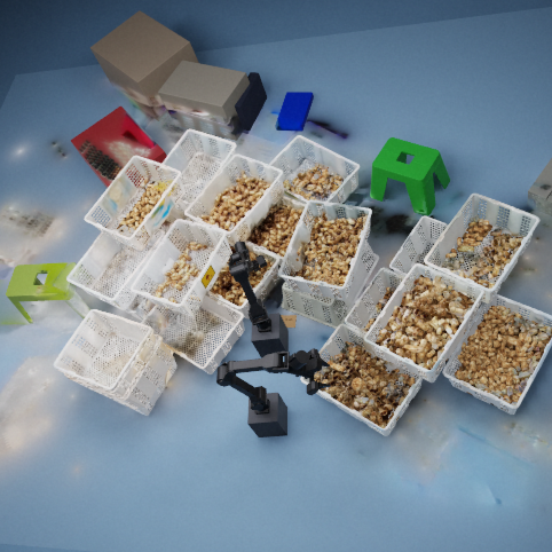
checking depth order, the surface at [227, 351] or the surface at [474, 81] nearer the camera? The surface at [227, 351], by the look of it.
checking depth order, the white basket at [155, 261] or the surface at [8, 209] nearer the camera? The white basket at [155, 261], by the look of it.
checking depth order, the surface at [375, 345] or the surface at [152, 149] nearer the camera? The surface at [375, 345], by the look of it.
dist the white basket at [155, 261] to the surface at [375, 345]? Somewhere around 1.30m.
